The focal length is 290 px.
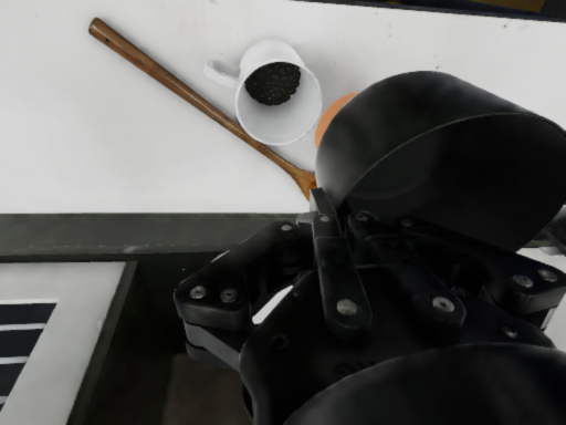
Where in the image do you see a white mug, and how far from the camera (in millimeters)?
[276,131], 273 millimeters

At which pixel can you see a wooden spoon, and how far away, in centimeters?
(201, 104), 29.8 centimeters

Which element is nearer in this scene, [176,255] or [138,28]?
[138,28]

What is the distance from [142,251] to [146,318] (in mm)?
97

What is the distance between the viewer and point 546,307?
90mm

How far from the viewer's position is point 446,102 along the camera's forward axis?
0.421ft

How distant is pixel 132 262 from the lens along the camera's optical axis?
0.34m

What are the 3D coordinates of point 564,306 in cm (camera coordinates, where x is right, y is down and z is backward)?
(33.1, 11.0, -34.1)

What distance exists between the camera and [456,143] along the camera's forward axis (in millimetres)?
219

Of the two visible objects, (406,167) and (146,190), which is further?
(146,190)

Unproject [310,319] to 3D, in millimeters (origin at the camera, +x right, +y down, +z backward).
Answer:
(8, 30, -82)

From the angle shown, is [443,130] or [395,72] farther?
[395,72]

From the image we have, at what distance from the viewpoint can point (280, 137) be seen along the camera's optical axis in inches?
10.41

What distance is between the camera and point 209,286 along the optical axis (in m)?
0.09

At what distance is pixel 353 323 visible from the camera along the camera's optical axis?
7.2cm

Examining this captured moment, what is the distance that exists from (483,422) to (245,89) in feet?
1.01

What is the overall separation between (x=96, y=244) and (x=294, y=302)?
348 millimetres

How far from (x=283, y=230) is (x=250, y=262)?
0.02 metres

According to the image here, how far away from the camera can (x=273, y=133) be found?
269mm
